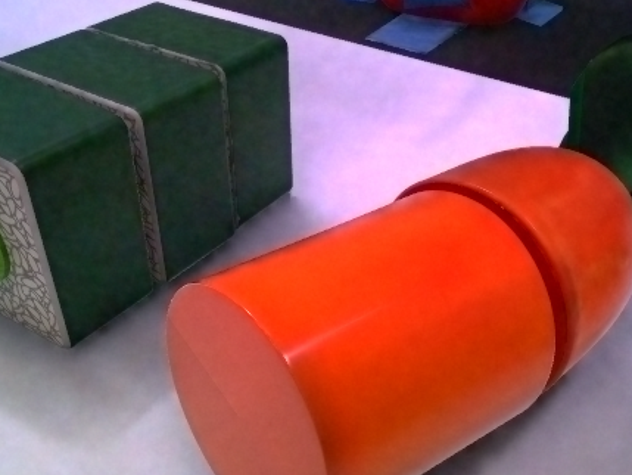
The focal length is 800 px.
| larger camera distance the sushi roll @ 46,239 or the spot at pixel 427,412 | sushi roll @ 46,239 |
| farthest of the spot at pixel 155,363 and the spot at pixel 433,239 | spot at pixel 155,363 |
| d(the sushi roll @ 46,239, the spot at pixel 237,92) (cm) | 4.8 |
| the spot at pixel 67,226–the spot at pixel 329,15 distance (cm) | 19.3 |
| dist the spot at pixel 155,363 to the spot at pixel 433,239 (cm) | 6.4 |
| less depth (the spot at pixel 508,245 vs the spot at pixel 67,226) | spot at pixel 508,245 |
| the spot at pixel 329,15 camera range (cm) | 30.5 |
